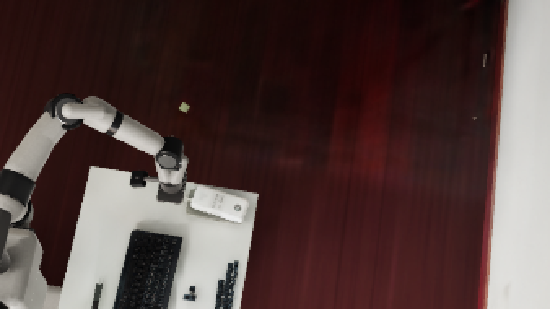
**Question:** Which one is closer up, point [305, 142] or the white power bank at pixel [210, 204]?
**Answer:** the white power bank at pixel [210, 204]

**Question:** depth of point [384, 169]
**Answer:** approx. 13.6 ft

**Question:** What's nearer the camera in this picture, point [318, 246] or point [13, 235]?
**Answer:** point [13, 235]

